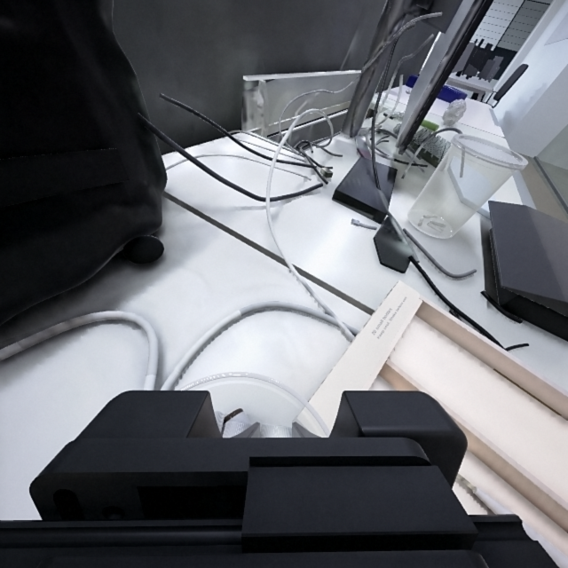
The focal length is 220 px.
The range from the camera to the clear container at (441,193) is 37.2 cm.
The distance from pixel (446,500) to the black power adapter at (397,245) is 39.1 cm.
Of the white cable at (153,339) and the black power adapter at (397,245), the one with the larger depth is the black power adapter.
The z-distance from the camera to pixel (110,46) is 22.8 cm.
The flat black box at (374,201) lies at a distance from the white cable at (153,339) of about 41.2 cm.
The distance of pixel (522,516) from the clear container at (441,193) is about 39.2 cm.
